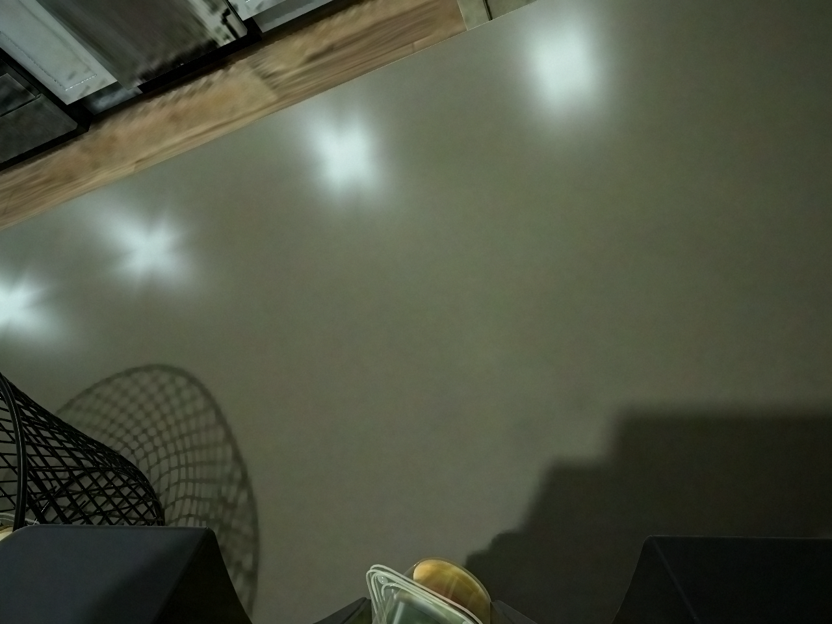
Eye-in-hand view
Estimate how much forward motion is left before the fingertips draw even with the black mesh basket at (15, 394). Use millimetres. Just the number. 69
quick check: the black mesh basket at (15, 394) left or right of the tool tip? left
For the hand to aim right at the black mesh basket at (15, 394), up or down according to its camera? up
